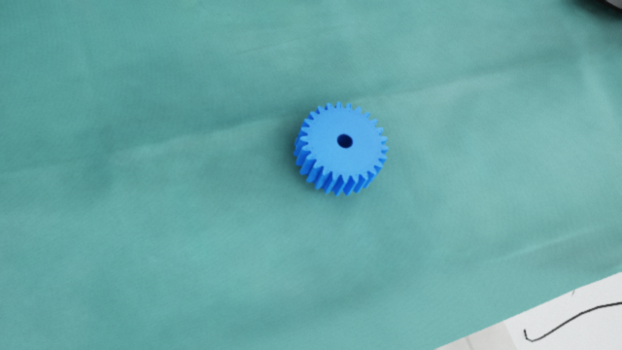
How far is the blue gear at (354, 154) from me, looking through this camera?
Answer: 60.1 cm.
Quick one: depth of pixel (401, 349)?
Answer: 57.9 cm.
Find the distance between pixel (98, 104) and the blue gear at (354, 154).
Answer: 23.5 cm.
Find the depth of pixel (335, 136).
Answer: 60.5 cm.
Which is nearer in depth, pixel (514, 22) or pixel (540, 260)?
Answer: Pixel (540, 260).
